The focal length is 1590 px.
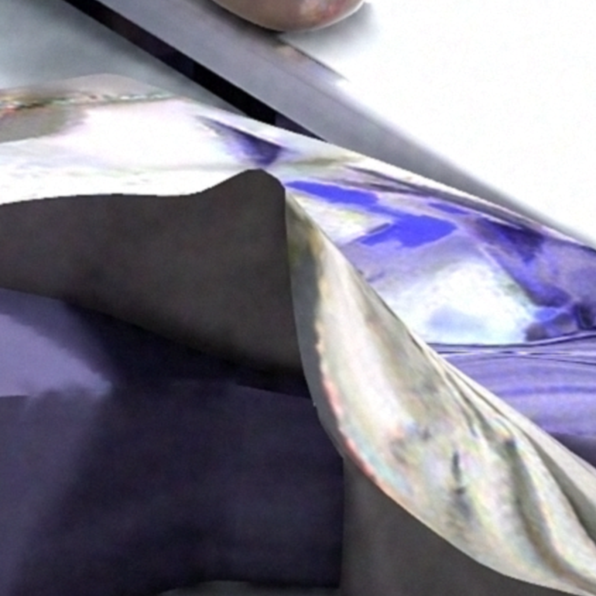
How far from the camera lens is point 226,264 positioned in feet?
1.741

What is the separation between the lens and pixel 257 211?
0.503 meters

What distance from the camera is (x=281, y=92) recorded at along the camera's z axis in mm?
864

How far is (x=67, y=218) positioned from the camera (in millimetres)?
542

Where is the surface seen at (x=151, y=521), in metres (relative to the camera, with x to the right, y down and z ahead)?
(-0.054, 0.082, 0.584)

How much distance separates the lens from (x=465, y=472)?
19.46 inches

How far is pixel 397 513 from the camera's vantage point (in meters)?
0.477

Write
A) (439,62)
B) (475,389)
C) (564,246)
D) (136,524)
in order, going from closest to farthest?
(475,389), (136,524), (564,246), (439,62)

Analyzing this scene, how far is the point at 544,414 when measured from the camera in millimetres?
580

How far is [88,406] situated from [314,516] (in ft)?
0.348

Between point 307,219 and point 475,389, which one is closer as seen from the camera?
point 307,219

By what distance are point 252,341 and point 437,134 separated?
0.278 metres

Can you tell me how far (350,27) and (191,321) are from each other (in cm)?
36.5

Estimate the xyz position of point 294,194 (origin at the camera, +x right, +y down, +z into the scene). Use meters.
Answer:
(-0.002, -0.049, 0.758)

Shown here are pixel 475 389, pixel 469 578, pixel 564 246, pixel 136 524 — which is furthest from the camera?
pixel 564 246

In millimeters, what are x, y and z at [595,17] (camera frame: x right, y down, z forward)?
(172, -163, 918)

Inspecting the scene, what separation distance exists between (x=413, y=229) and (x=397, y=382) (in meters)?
0.240

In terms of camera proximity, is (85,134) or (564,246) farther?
(85,134)

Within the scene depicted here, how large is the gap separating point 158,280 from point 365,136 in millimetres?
305

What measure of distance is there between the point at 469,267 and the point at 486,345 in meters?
0.052

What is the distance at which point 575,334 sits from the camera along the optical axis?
2.233 feet

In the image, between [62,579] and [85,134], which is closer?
[62,579]

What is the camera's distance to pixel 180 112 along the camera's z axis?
83.8cm
